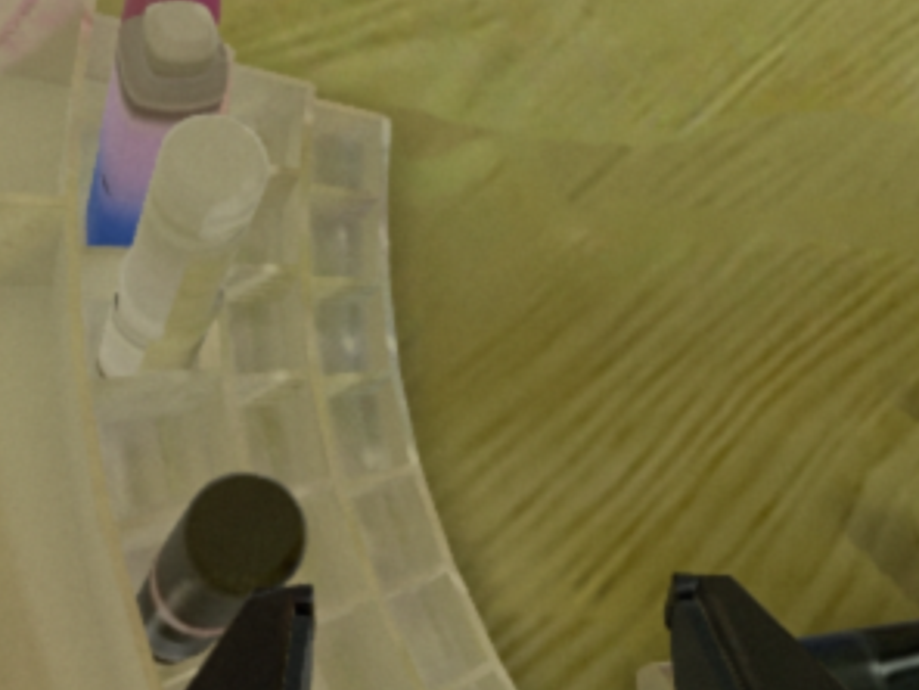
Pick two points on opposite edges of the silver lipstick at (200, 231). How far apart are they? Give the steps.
Physical size ≈ 1.6 cm
Edge pixels: (143, 212), (238, 245)
Size in pixels = √((238 - 143)² + (245 - 212)²) = 101 px
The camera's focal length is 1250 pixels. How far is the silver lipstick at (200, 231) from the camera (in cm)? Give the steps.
Distance from the camera = focal length · physical size / size in pixels = 1250 · 1.6 / 101 = 19.8 cm
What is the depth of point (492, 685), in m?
0.257
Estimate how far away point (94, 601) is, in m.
0.242
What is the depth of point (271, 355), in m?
0.280
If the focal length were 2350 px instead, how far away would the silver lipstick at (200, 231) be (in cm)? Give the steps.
Distance from the camera = focal length · physical size / size in pixels = 2350 · 1.6 / 101 = 37.2 cm
